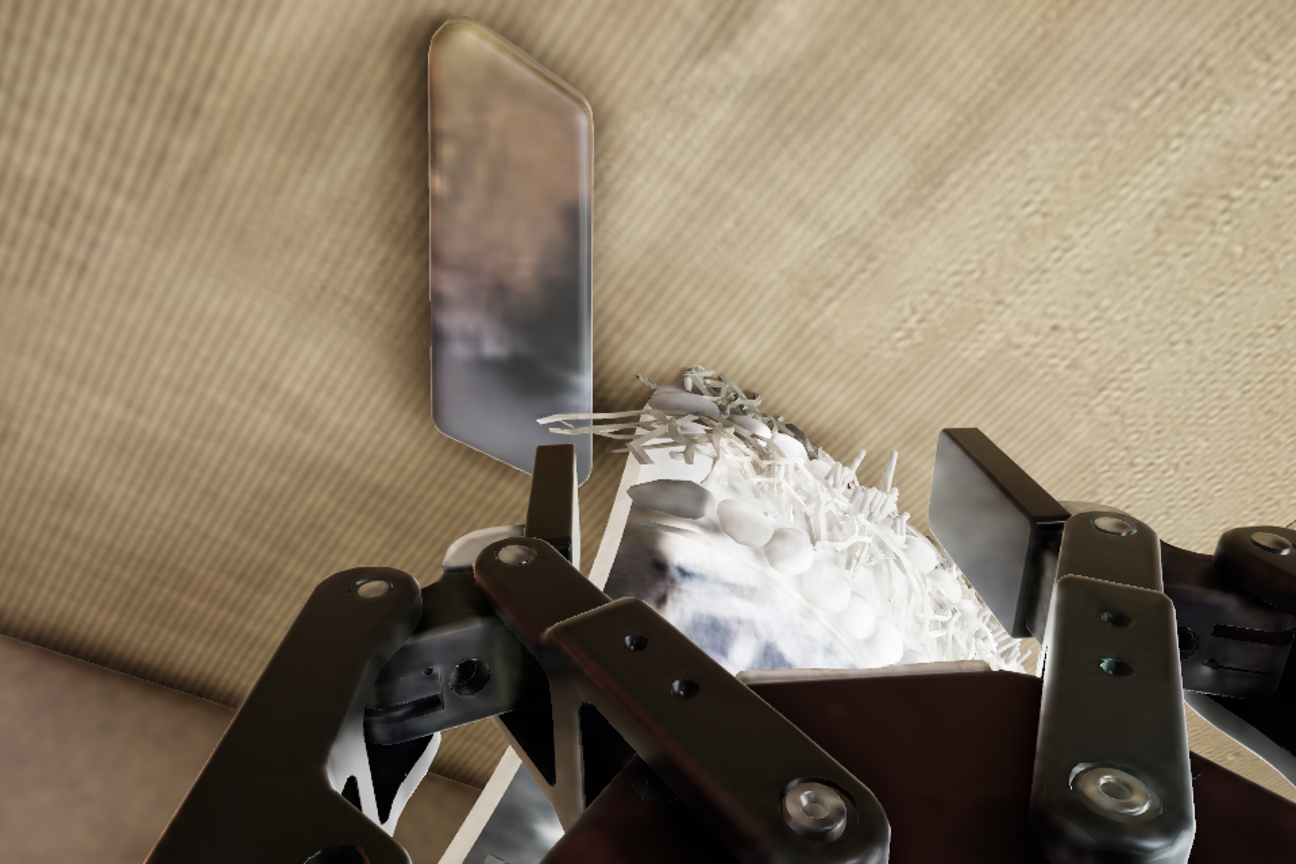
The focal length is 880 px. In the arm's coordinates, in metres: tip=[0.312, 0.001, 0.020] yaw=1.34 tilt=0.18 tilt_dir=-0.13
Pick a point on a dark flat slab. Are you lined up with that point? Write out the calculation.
Dark flat slab: at (533, 169)
Going straight down, the gripper lands at: (682, 262)
Error right in the image ≈ -0.042 m
Error up in the image ≈ 0.033 m
Image right, in the arm's axes = (cos(yaw), sin(yaw)) = (cos(1.34), sin(1.34)) = (0.229, 0.973)
Image up, in the arm's axes = (-sin(yaw), cos(yaw)) = (-0.973, 0.229)
Move = error right · image right + error up · image up = -0.042 · (0.229, 0.973) + 0.033 · (-0.973, 0.229) = (-0.042, -0.033) m
Target = tip + move = (0.312, 0.001) + (-0.042, -0.033) = (0.270, -0.032) m
Distance to move = √((-0.042)² + (-0.033)²) = 0.053 m
Lined up (within 0.02 m)? 0.053 ≥ 0.02, so no
